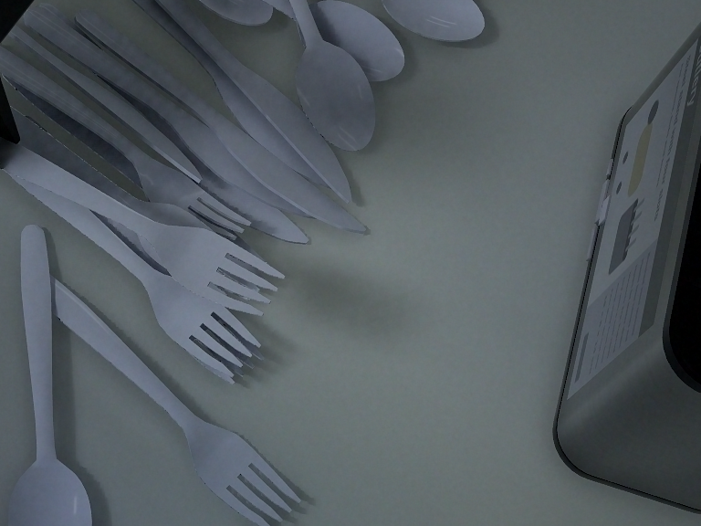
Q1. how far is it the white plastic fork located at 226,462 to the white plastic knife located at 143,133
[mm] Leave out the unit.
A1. 141

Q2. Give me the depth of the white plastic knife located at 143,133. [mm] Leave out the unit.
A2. 695

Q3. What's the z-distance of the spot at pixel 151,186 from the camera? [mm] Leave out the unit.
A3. 688

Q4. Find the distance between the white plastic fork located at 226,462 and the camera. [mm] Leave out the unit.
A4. 665

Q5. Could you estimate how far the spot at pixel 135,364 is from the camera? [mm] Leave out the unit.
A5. 664

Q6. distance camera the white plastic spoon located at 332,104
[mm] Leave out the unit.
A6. 731

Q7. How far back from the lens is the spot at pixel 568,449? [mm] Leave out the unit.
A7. 685

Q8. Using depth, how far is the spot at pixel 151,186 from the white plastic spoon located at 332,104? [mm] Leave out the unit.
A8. 93

